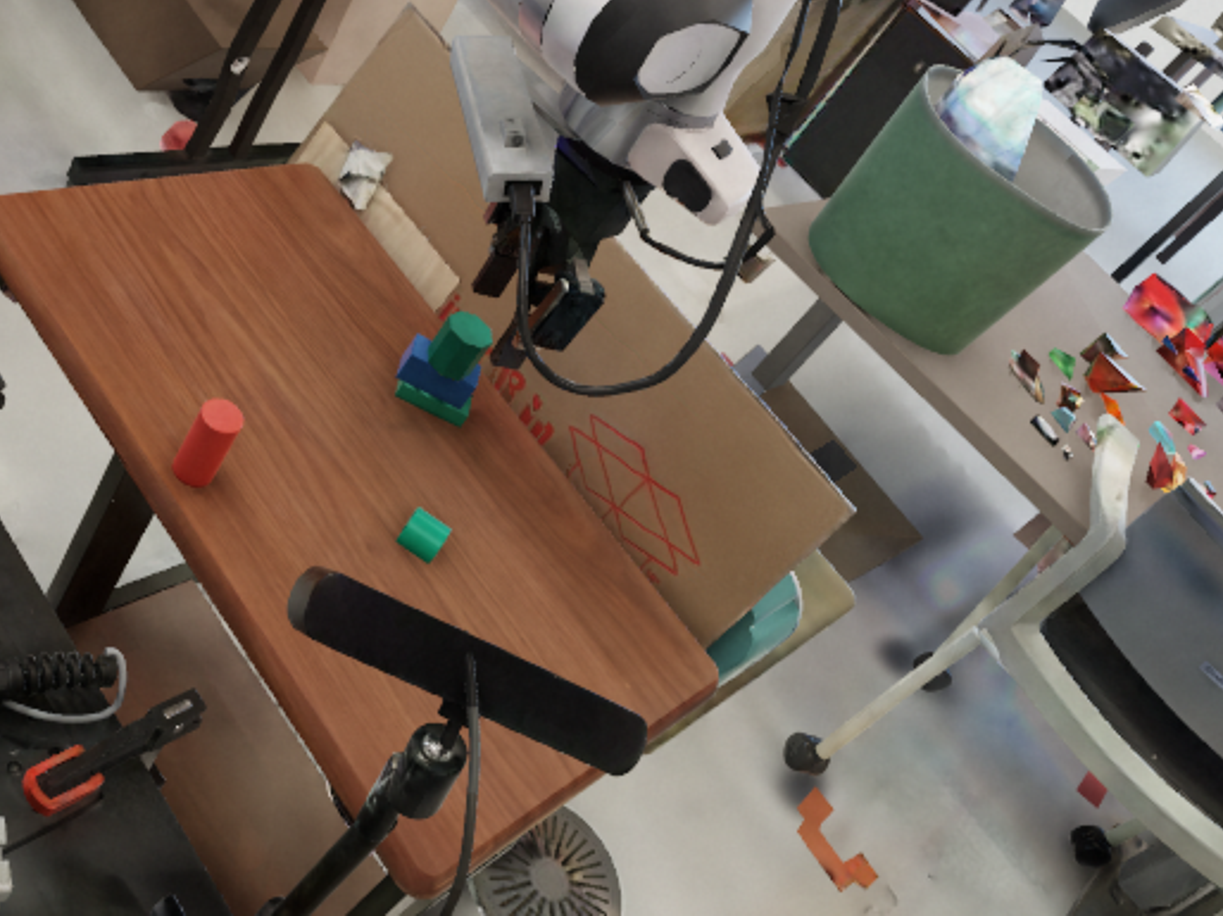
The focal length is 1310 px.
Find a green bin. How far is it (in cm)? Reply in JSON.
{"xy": [914, 255], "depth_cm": 191.4}
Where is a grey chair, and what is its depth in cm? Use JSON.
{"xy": [1209, 667], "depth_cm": 171.7}
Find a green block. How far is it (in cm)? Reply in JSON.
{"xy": [472, 346], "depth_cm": 101.4}
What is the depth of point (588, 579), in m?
1.025
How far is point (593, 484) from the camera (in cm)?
110.2
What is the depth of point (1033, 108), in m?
1.833
